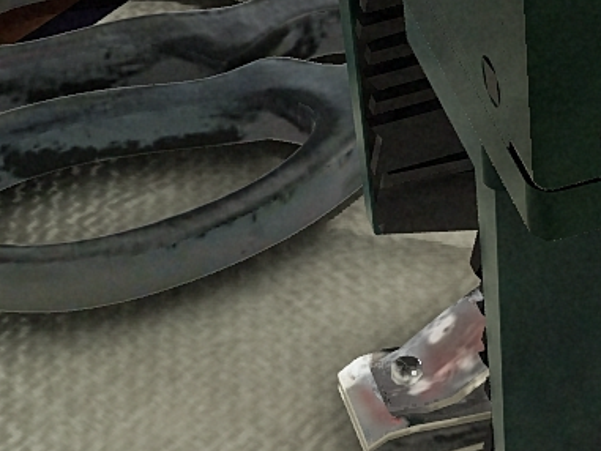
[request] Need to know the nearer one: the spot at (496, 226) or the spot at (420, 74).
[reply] spot at (496, 226)
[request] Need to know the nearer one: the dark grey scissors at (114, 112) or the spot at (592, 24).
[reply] spot at (592, 24)
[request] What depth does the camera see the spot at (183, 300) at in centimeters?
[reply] 35.2
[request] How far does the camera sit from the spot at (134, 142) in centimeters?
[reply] 37.0
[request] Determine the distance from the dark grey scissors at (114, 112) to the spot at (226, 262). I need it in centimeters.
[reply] 3.2
